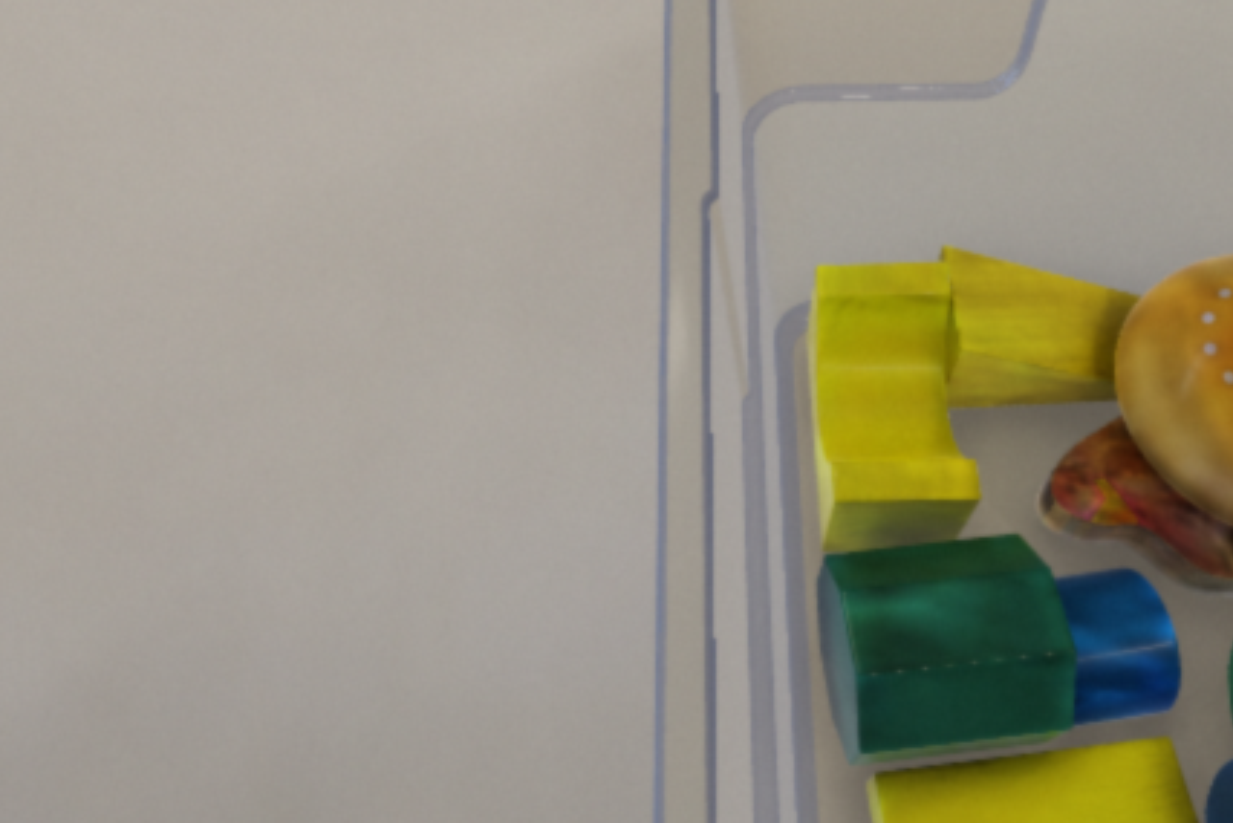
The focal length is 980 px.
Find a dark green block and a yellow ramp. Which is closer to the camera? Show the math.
Dark green block: at (913, 691), depth ≈ 17.5 cm
Yellow ramp: at (988, 321), depth ≈ 22.3 cm
Comparison: 17.5 < 22.3
Closer: dark green block
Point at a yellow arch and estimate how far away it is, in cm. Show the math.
Pixel: (870, 347)
Edges: (811, 410), (946, 401)
Span in the image = sqrt((946 - 811)^2 + (410 - 401)^2) = 135 px
True span ≈ 3.1 cm
Distance from the camera = focal length * true span / span in the image = 980 * 3.1 / 135 = 22.5 cm
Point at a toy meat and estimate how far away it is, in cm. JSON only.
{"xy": [1107, 469], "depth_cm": 22.0}
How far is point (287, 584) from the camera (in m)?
0.23
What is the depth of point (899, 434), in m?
0.22
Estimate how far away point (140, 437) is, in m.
0.25
